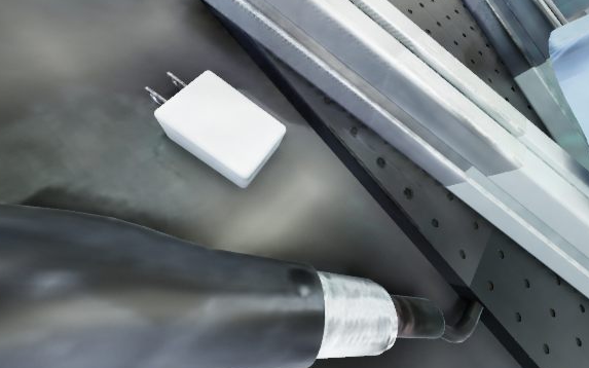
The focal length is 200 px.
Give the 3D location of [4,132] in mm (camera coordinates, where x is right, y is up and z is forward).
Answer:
(-121, 22, 83)

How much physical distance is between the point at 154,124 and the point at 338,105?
0.104 meters

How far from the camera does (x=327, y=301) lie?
73 millimetres

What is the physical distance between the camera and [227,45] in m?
0.125

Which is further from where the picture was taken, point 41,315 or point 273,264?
point 273,264

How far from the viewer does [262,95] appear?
0.123 m

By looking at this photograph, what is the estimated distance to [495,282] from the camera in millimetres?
123

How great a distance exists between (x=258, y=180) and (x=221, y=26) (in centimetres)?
10.9

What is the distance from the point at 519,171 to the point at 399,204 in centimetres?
5.6

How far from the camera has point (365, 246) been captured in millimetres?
118

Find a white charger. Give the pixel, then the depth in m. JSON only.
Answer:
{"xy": [228, 118], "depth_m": 0.088}

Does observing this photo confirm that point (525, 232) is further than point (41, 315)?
Yes

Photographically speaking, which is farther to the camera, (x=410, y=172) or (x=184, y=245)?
(x=410, y=172)

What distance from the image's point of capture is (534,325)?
0.405 feet

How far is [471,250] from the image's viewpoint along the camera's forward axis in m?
0.124

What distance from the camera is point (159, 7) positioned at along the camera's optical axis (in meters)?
0.117

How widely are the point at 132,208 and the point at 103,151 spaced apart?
0.099ft

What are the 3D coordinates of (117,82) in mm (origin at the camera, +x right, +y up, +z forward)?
(-91, 53, 100)
